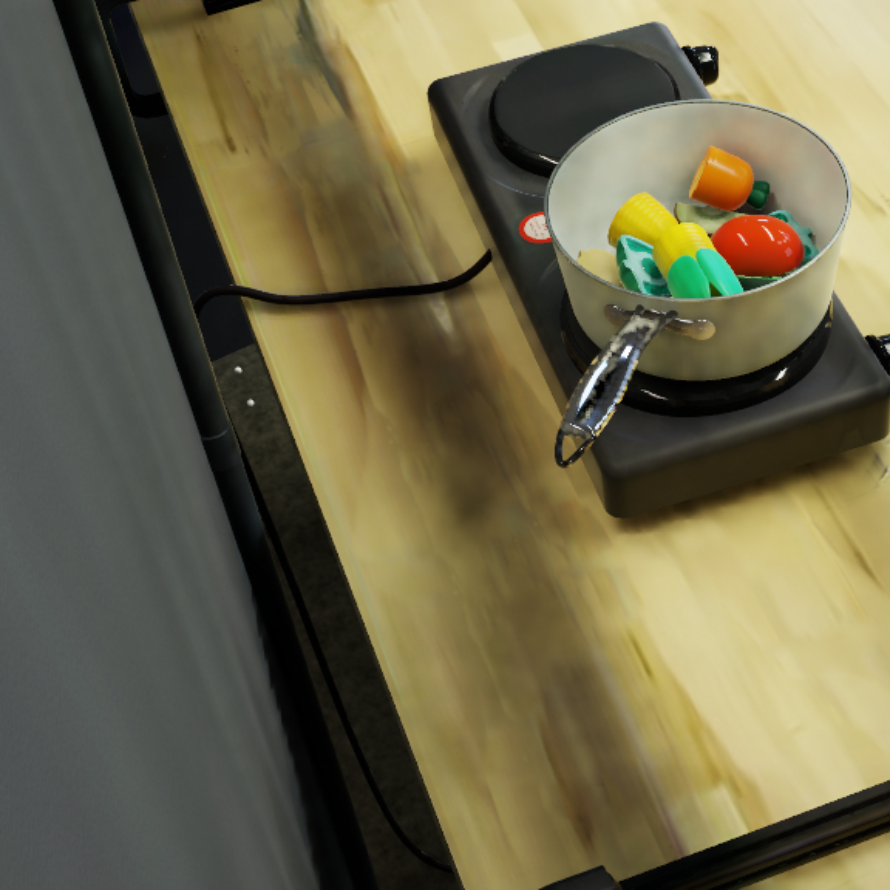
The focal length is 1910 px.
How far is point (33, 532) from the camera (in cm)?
42.8
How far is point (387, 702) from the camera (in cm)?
203.7
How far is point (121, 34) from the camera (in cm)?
205.0
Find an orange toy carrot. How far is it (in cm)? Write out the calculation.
Location: (720, 189)
Opposite edges: (697, 170), (767, 198)
Apparent size = √((767 - 697)² + (198 - 170)²) = 75 px
True size ≈ 4.9 cm
Distance from the camera = focal length × true size / apparent size = 1910 × 4.9 / 75 = 124.8 cm
